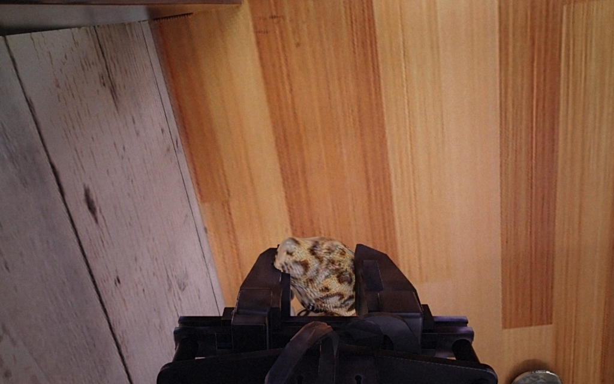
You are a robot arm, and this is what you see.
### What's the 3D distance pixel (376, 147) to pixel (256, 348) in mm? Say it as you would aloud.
One hundred thirty-nine millimetres.

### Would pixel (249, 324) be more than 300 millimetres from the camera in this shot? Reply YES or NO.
NO.

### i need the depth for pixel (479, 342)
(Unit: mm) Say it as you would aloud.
Three hundred five millimetres.

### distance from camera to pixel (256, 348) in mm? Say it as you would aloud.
One hundred fifty-six millimetres.

